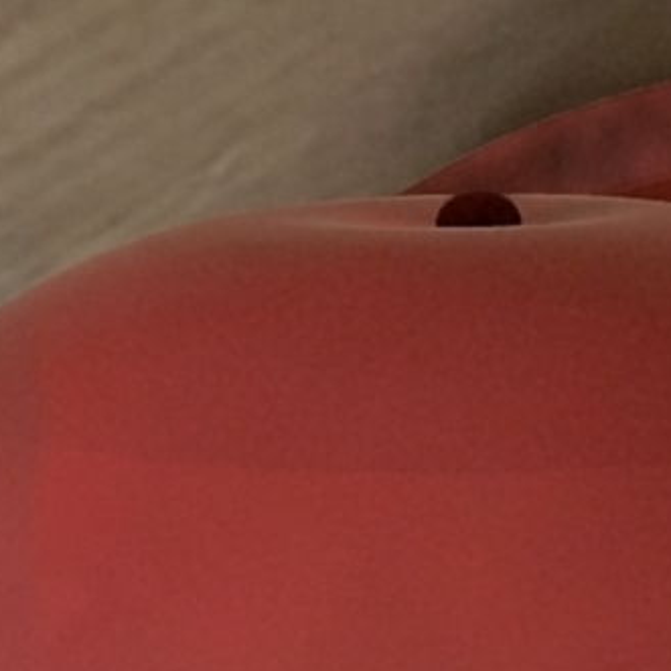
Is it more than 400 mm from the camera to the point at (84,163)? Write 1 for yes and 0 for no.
0
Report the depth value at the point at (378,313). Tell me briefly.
It's about 66 mm away.
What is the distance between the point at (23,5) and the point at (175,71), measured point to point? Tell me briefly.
It comes to 21 mm.
